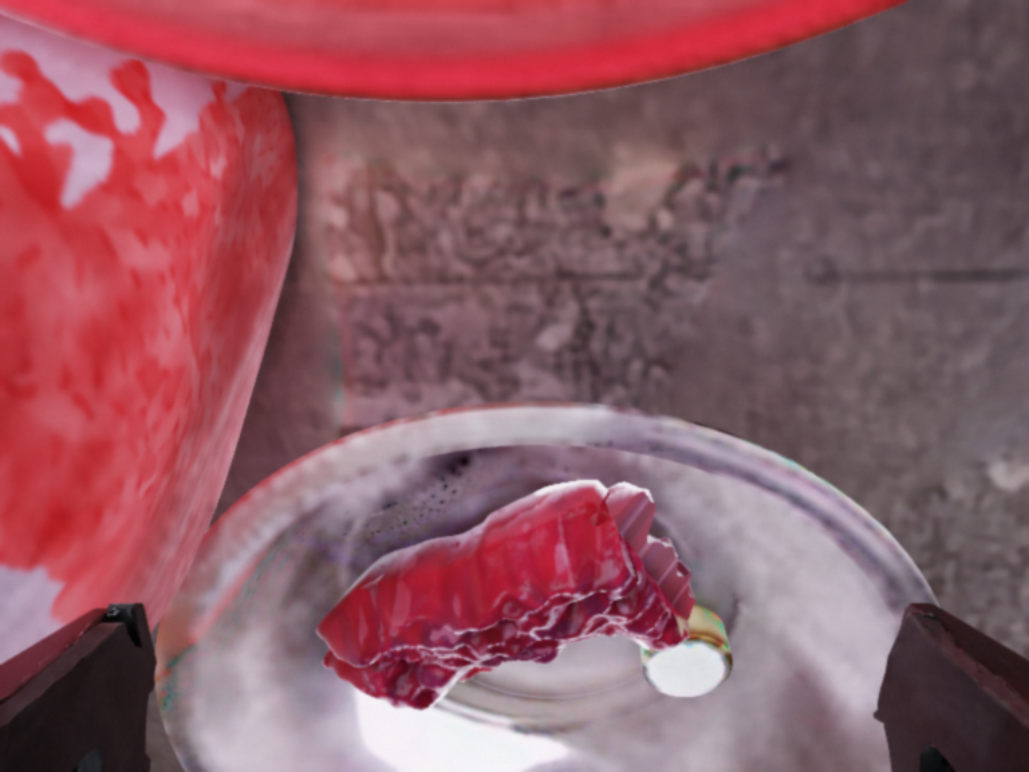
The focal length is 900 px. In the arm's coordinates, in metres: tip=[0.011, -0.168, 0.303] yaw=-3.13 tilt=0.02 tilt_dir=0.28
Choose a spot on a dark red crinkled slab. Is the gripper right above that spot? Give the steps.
Dark red crinkled slab: at (476, 599)
Where the gripper would land: (537, 76)
Error right in the picture ≈ -0.023 m
Error up in the picture ≈ -0.201 m
Picture right, in the arm's axes = (cos(yaw), sin(yaw)) = (cos(-3.13), sin(-3.13)) = (-1.000, -0.012)
Picture up, in the arm's axes = (-sin(yaw), cos(yaw)) = (0.012, -1.000)
Move = error right × picture right + error up × picture up = -0.023 × (-1.000, -0.012) + (-0.201) × (0.012, -1.000) = (0.021, 0.201) m
Goal = tip + move = (0.011, -0.168) + (0.021, 0.201) = (0.032, 0.033) m
Length of the move = √(0.021² + 0.201²) = 0.202 m
Lined up (within 0.02 m)? 0.202 ≥ 0.02, so no
